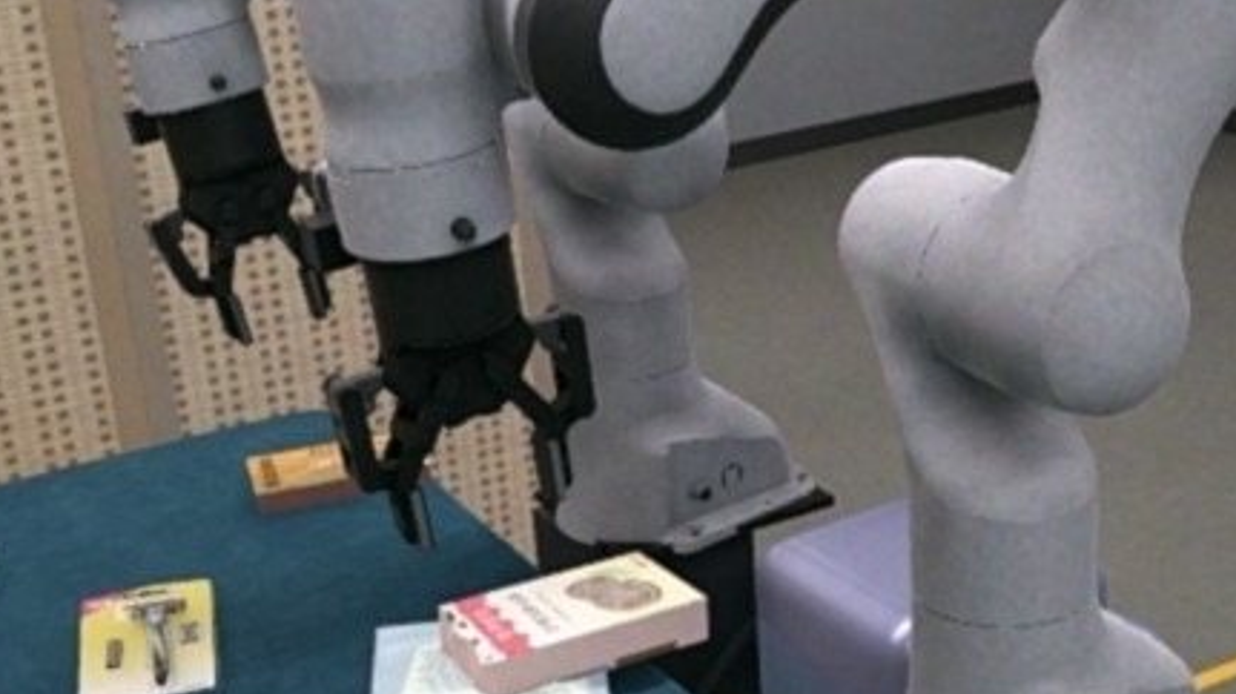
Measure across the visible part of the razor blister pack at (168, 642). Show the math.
Physical size: about 9.9 cm
Opposite edges: (80, 660), (217, 633)
Size in the image = sqrt((217 - 80)^2 + (660 - 633)^2) = 140 px
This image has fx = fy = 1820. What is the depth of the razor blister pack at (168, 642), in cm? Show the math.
Distance from the camera = focal length * physical size / size in the image = 1820 * 9.9 / 140 = 128.7 cm
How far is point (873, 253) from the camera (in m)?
1.040
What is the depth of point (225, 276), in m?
1.266
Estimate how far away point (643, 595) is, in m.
1.299
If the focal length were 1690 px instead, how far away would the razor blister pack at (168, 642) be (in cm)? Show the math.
Distance from the camera = focal length * physical size / size in the image = 1690 * 9.9 / 140 = 119.5 cm
